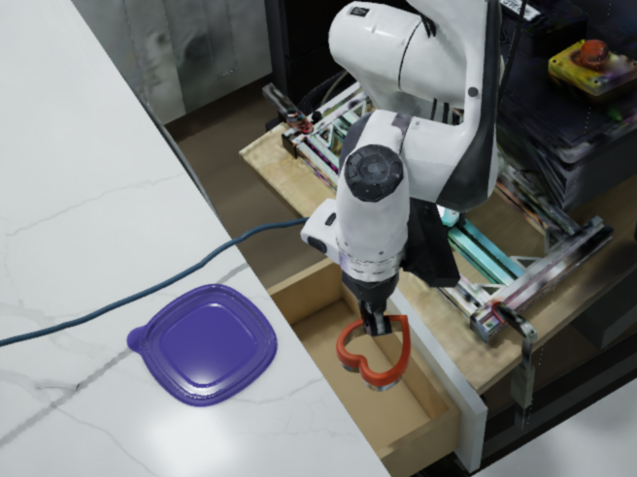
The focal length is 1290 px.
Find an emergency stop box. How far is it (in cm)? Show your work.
Pixel: (626, 71)
Edges: (556, 54), (632, 91)
Size in the image = √((632 − 556)² + (91 − 54)²) = 85 px
Actual size ≈ 13.4 cm
Distance from the camera = focal length × actual size ÷ size in the image = 1290 × 13.4 ÷ 85 = 203.4 cm
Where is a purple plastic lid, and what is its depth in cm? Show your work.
Pixel: (220, 330)
Edges: (157, 382), (258, 308)
Size in the image = √((258 − 157)² + (382 − 308)²) = 125 px
Actual size ≈ 17.4 cm
Distance from the camera = focal length × actual size ÷ size in the image = 1290 × 17.4 ÷ 125 = 179.6 cm
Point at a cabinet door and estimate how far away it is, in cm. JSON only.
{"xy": [205, 35], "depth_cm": 291.1}
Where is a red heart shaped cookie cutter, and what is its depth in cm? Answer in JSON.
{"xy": [388, 379], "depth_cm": 169.5}
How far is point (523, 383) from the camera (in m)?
2.034
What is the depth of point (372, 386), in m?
1.719
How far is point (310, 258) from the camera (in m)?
2.964
